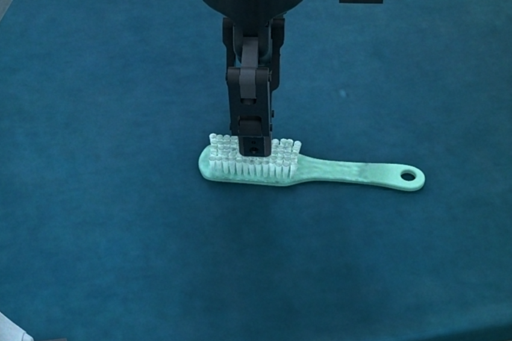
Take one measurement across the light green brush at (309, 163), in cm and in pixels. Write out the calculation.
True size ≈ 16.1 cm
Opposite edges: (200, 156), (422, 172)
Apparent size = √((422 - 200)² + (172 - 156)²) = 223 px
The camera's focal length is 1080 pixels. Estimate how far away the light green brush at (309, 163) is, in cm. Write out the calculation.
Distance = focal length · true size / apparent size = 1080 · 16.1 / 223 = 78.0 cm
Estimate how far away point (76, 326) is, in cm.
69.2
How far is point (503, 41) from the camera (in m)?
0.884
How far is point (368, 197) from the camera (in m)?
0.765
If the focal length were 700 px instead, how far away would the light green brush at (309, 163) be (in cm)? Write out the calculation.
Distance = focal length · true size / apparent size = 700 · 16.1 / 223 = 50.5 cm
